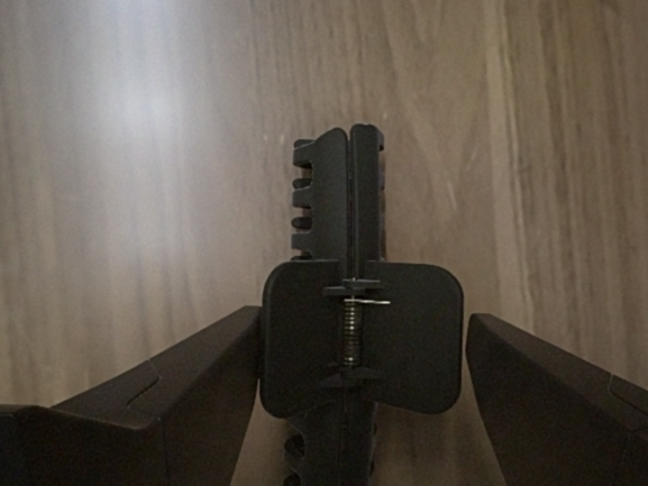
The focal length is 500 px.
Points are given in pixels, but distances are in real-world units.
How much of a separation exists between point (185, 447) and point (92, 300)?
10.0cm

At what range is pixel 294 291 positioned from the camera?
0.350 ft

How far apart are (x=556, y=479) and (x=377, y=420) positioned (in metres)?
0.094

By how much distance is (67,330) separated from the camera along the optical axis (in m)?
0.150

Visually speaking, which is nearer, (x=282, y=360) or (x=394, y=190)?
(x=282, y=360)

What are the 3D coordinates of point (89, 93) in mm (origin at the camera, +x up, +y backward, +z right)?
(45, -151, -70)

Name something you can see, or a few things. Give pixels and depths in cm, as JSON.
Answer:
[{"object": "black hair clip", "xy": [328, 337], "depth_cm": 11.7}]

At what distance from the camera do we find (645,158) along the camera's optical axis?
0.173 m

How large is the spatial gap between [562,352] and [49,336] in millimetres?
139

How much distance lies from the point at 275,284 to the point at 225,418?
29 mm

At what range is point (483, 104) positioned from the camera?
165mm

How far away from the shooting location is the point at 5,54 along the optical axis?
0.485 ft

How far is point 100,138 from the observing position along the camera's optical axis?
151 mm

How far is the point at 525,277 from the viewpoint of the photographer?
0.167m

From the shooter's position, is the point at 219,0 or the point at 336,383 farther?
the point at 219,0

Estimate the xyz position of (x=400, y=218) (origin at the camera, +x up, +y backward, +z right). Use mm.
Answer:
(8, -162, 25)

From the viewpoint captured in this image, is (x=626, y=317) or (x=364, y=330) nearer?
(x=364, y=330)

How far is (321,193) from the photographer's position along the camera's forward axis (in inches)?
5.02
